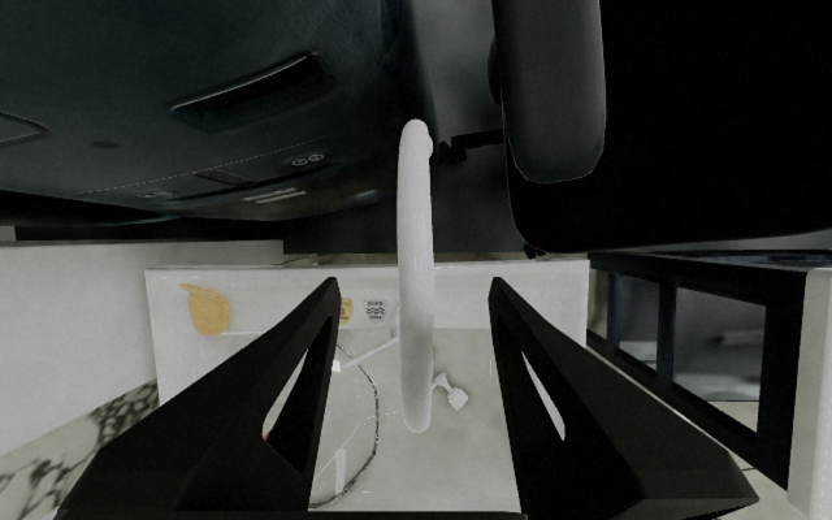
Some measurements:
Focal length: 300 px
how far ahead along the gripper direction is the white tap lever Answer: Around 11.5 centimeters.
How far does the white tap lever sit to either side of the jaws? Answer: Left: 2.4 centimeters.
Operator check: point (436, 321) left or right of TCP? Answer: Right.
left or right of the gripper, point (512, 96)? Answer: Right.
Is point (47, 1) found on the right side of the jaws from the camera's view? True or false? Answer: False.
